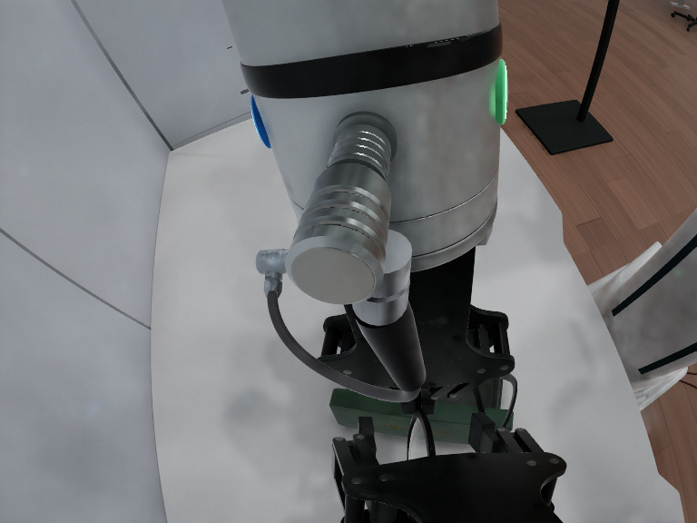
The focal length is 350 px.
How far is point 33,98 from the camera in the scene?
0.27 meters

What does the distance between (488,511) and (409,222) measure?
9.3 cm

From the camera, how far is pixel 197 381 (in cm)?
39.8

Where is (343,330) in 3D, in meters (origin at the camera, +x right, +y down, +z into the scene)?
(-0.002, 0.033, 0.170)

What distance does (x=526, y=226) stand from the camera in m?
0.42

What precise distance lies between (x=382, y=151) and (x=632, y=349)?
2.691 feet

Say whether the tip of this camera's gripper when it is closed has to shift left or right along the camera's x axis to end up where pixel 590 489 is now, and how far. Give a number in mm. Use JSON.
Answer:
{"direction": "right", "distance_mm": 216}

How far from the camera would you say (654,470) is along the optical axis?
0.791ft

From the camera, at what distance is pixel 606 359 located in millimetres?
321

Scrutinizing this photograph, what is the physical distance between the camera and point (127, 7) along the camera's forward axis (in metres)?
0.39

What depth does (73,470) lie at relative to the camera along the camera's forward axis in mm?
221

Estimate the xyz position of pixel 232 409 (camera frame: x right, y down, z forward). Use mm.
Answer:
(-136, 173, 375)

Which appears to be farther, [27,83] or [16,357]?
[27,83]

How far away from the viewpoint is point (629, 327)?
0.57 meters

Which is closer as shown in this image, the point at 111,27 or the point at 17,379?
the point at 17,379

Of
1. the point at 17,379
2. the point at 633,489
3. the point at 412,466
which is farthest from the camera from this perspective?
the point at 633,489

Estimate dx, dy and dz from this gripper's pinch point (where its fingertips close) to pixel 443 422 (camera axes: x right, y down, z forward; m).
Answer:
(0.037, 0.038, 0.086)

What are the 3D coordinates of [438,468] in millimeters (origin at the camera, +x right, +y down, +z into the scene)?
(34, 79, 116)

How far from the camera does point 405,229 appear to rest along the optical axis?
0.232ft

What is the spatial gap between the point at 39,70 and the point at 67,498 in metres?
0.48

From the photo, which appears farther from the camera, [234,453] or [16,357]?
[234,453]

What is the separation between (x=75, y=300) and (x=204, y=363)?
0.18 meters

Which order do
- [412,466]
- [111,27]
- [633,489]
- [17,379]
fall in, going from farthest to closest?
1. [111,27]
2. [633,489]
3. [17,379]
4. [412,466]

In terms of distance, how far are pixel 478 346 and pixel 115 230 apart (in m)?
0.48

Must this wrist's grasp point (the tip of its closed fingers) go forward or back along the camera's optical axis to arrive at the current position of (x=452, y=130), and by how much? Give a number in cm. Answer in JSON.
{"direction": "back", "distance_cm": 11.8}

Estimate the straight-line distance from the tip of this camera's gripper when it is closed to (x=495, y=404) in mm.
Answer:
185

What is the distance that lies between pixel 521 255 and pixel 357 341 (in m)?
0.34
